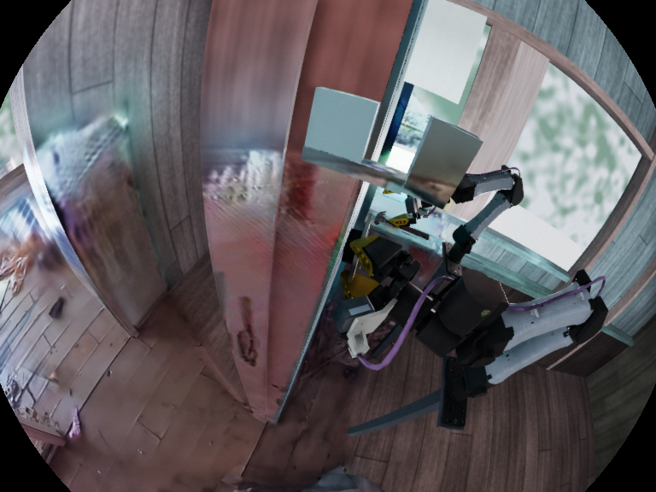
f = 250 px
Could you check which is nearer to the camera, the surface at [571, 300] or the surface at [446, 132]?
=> the surface at [446, 132]
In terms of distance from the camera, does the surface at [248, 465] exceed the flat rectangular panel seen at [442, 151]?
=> yes
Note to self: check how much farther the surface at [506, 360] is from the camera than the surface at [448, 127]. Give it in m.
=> approx. 0.262 m
